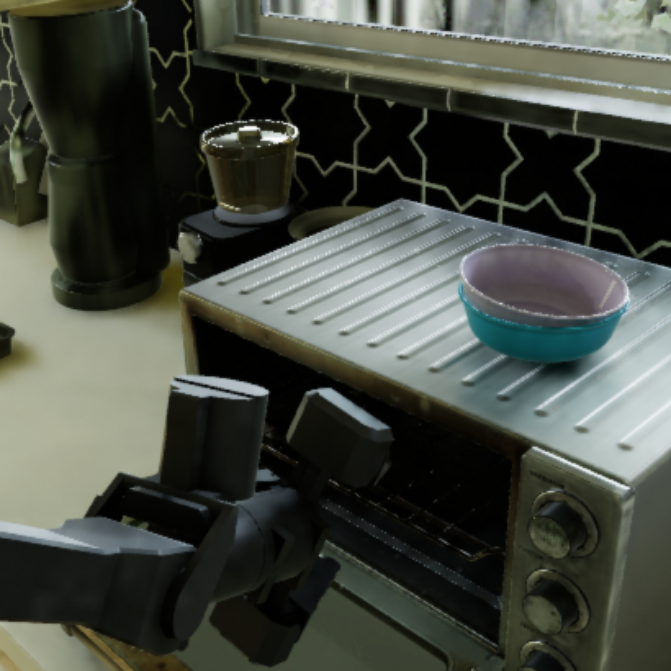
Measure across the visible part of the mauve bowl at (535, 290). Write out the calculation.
Real size ≈ 11.9 cm
Edge pixels: (463, 285), (626, 285)
Apparent size = 626 − 463 = 163 px
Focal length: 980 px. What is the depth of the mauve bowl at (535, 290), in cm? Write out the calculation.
Depth = focal length × real size / apparent size = 980 × 11.9 / 163 = 71.5 cm
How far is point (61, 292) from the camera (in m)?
1.43
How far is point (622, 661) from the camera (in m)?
0.64
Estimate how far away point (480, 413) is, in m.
0.64
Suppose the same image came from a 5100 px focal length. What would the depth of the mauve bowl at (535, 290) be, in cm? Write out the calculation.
Depth = focal length × real size / apparent size = 5100 × 11.9 / 163 = 372.3 cm
